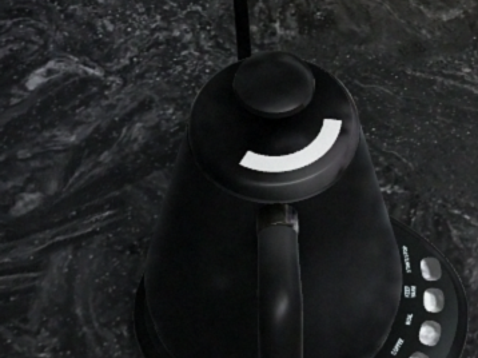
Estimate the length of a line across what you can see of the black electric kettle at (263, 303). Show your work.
Actual span ≈ 13.5 cm
Opposite edges: (146, 303), (399, 303)
Span in pixels = 399 - 146 = 253 px
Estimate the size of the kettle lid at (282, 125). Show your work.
Actual span ≈ 7.8 cm
Opposite edges: (188, 125), (359, 125)
Span in pixels = 359 - 188 = 171 px
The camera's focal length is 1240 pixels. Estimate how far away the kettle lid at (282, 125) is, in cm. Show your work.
Depth = focal length * actual span / span in pixels = 1240 * 7.8 / 171 = 56.6 cm
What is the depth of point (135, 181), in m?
0.782
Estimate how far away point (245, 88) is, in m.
0.544
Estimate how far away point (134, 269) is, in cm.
74.8
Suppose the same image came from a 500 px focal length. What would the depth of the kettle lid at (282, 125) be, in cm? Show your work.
Depth = focal length * actual span / span in pixels = 500 * 7.8 / 171 = 22.8 cm
